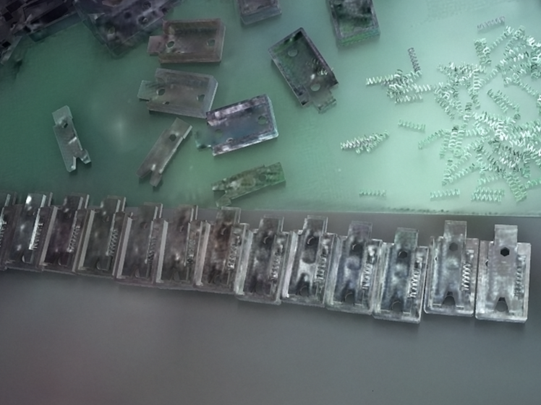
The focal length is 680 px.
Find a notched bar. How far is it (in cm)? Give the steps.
Position in the image: (160, 154)
Opposite edges: (151, 171), (183, 120)
Apparent span = √((183 - 151)² + (171 - 120)²) = 60 px
True span ≈ 2.8 cm
Distance from the camera = focal length × true span / apparent span = 680 × 2.8 / 60 = 31.7 cm
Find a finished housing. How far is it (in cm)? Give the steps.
Position in the image: (270, 257)
Opposite edges: (257, 302), (268, 214)
Apparent span = √((268 - 257)² + (302 - 214)²) = 89 px
True span ≈ 3.9 cm
Distance from the camera = focal length × true span / apparent span = 680 × 3.9 / 89 = 29.8 cm
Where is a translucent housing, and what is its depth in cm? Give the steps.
Position in the image: (298, 69)
Opposite edges: (284, 37), (329, 106)
Apparent span = √((329 - 284)² + (106 - 37)²) = 82 px
True span ≈ 3.8 cm
Distance from the camera = focal length × true span / apparent span = 680 × 3.8 / 82 = 31.5 cm
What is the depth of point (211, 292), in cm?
28.9
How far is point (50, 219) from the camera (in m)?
0.309
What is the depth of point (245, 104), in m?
0.304
